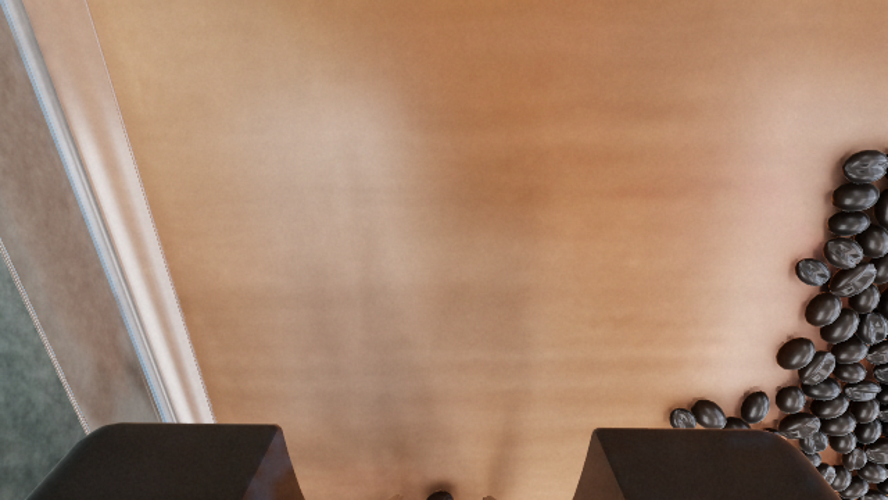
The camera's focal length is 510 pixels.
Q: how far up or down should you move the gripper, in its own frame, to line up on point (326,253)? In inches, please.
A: 3.1 in up.
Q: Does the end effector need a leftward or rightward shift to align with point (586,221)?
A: Right.
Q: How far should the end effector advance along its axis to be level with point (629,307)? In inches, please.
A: 0.2 in.
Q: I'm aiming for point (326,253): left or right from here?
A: Left.
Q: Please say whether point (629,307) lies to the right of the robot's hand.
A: Yes.
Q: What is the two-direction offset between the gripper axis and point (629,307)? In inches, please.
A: 1.9 in right, 2.6 in up.
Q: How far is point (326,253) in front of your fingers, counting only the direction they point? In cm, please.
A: 0.5 cm.
